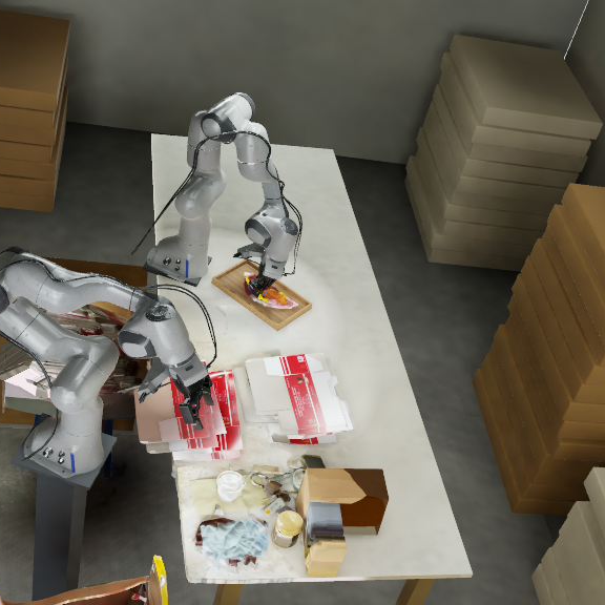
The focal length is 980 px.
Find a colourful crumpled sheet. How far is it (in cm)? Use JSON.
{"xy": [284, 301], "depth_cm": 348.4}
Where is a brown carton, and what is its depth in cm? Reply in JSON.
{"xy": [362, 518], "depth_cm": 278.3}
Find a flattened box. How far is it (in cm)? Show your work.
Pixel: (273, 391)
Endpoints: (253, 396), (328, 388)
Size in pixels = √((328 - 253)² + (396 - 388)²) = 75 px
True size ≈ 24.7 cm
Depth = focal length × true size / size in pixels = 980 × 24.7 / 75 = 322.7 cm
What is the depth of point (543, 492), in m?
4.167
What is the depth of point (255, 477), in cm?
289.7
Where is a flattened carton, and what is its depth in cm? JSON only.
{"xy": [232, 422], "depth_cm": 300.8}
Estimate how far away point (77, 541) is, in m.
3.098
